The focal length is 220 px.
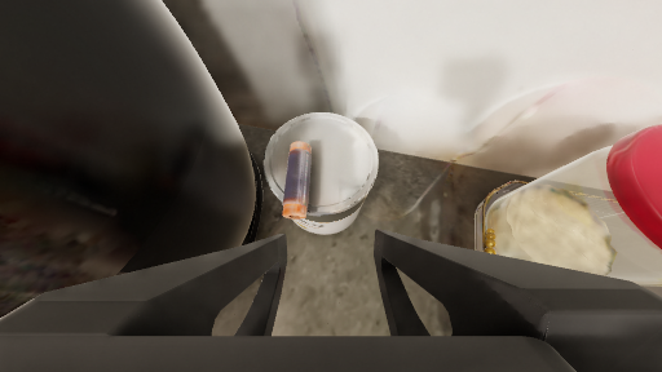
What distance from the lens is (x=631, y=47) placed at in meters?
0.150

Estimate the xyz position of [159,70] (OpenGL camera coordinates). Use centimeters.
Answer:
(-8.2, 5.5, -10.4)

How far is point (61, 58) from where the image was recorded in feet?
0.231

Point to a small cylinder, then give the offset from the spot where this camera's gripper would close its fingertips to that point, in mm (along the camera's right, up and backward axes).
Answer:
[291, 194], offset (-27, 22, -46)

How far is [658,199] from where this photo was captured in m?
0.123

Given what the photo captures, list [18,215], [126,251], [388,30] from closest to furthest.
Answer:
[18,215] → [126,251] → [388,30]

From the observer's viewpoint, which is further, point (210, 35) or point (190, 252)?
point (210, 35)

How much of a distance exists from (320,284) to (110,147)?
0.694ft

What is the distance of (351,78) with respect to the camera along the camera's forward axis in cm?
22.0

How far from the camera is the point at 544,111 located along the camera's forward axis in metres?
0.208

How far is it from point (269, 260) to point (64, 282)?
0.274 feet

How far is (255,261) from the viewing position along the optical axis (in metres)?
0.065

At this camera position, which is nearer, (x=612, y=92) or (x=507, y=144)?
(x=612, y=92)

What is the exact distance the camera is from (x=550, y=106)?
203 mm

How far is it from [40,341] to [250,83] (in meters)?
0.278

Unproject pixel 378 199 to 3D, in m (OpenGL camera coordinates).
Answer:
(0.060, -0.017, -0.279)

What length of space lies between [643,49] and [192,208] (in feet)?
1.042

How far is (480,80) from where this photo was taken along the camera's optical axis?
19.4 centimetres
